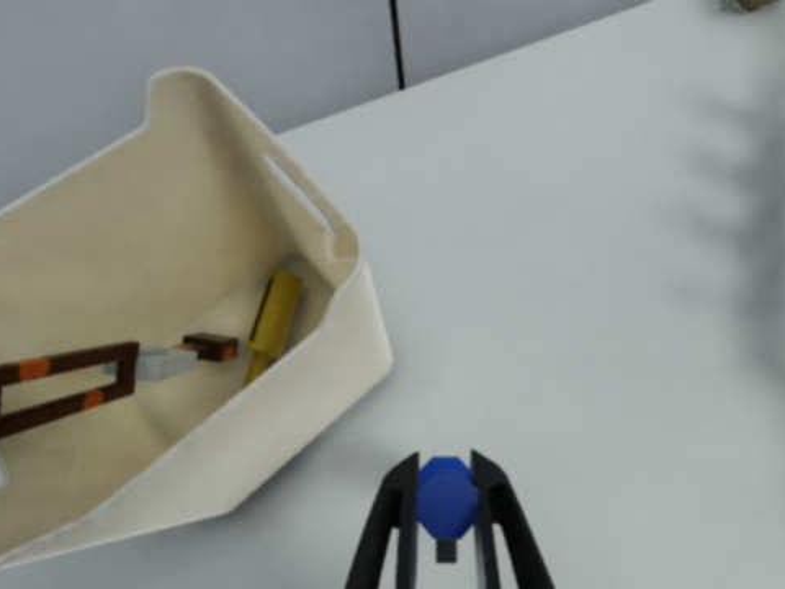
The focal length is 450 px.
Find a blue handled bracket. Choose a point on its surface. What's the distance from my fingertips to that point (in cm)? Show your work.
Where the fingertips would meet: pixel (446, 461), depth ≈ 10.1 cm
Blue handled bracket: pixel (434, 508), depth ≈ 8.6 cm
Forward = object depth - fingertip depth = 8.6 - 10.1 = -1.5 cm
Right of the fingertips ≈ -0.3 cm
Down from the fingertips ≈ 0.3 cm
Total distance = √(forward² + right² + down²) = √((-1.5)² + (-0.3)² + 0.3²) = 1.6 cm
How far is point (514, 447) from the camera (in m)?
0.214
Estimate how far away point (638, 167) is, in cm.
27.4
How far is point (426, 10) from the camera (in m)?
0.266
